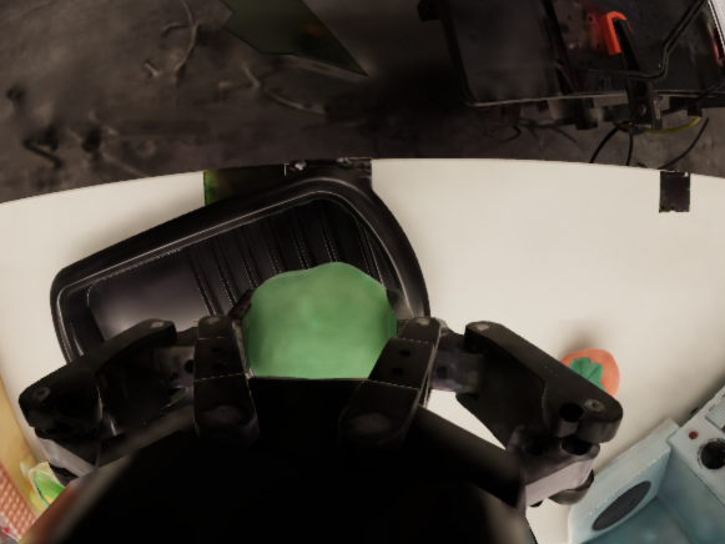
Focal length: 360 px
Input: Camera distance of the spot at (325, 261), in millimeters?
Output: Its depth is about 216mm.
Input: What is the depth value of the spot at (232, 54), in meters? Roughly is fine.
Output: 0.82m, roughly.
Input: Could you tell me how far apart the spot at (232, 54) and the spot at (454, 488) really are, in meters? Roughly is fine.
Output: The distance is about 1.06m.
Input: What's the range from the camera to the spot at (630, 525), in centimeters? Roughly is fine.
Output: It's 29cm away.
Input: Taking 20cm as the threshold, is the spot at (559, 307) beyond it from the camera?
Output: yep
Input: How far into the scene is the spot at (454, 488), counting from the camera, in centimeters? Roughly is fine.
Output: Looks like 3cm.
